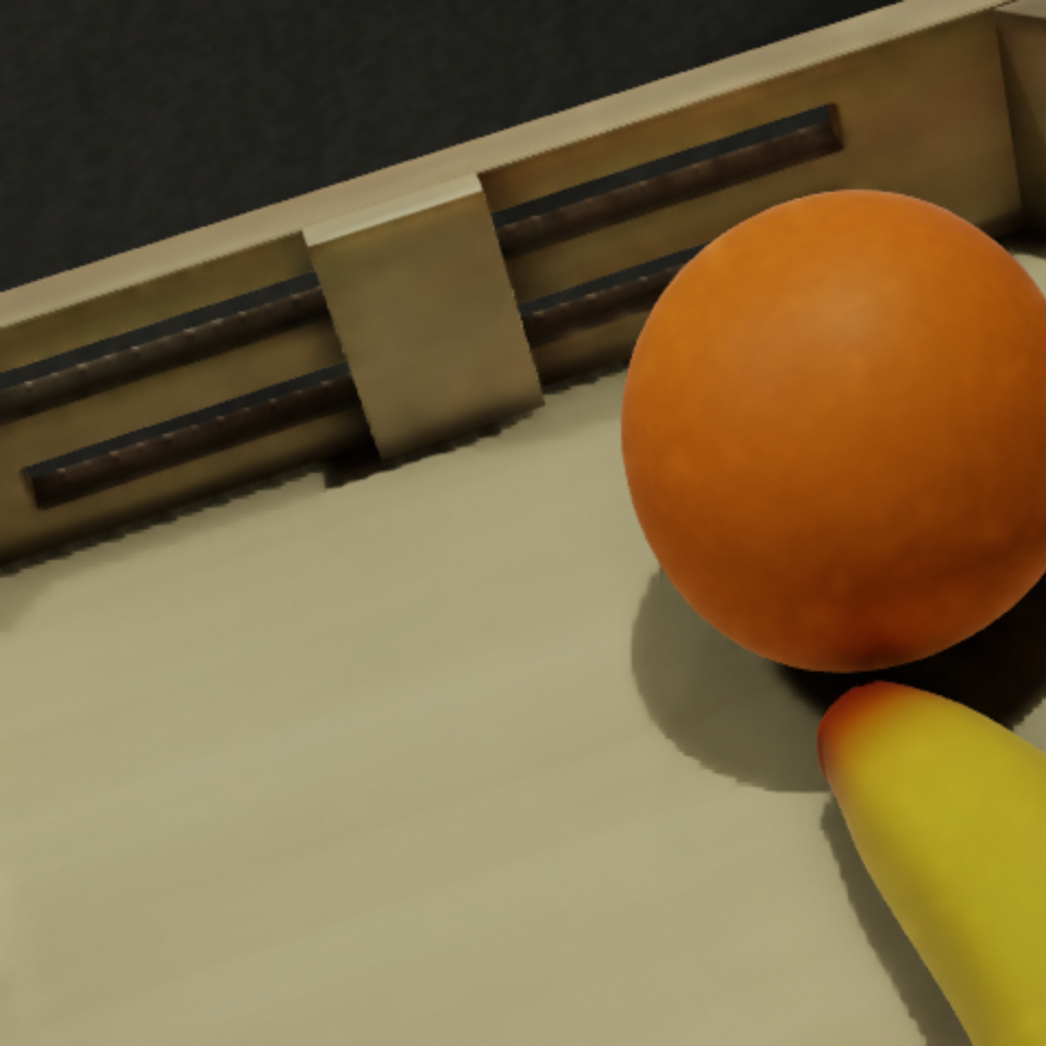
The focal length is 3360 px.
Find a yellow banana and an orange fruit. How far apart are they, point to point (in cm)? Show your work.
Yellow banana: at (940, 787), depth ≈ 46.5 cm
Orange fruit: at (892, 336), depth ≈ 47.8 cm
Offset across the image ≈ 6.3 cm
Depth offset = 47.8 − 46.5 = 1.3 cm
Straight-line distance = √(offset across the image² + depth offset²) = √(6.3² + 1.3²) = 6.4 cm
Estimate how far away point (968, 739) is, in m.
0.472
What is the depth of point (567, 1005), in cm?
48.7
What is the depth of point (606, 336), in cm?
57.8
